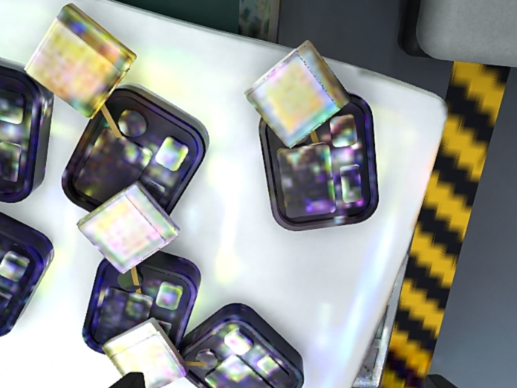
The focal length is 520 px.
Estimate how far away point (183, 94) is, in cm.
18.9
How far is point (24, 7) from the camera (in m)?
0.18
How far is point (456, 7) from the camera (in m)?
0.69
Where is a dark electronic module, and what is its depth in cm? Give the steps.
Location: (241, 386)
Endpoints: (127, 330), (304, 379)
Size in the image = √((304 - 127)² + (379 - 330)²) = 184 px
Real size ≈ 7.7 cm
Depth = focal length × real size / size in the image = 520 × 7.7 / 184 = 21.8 cm
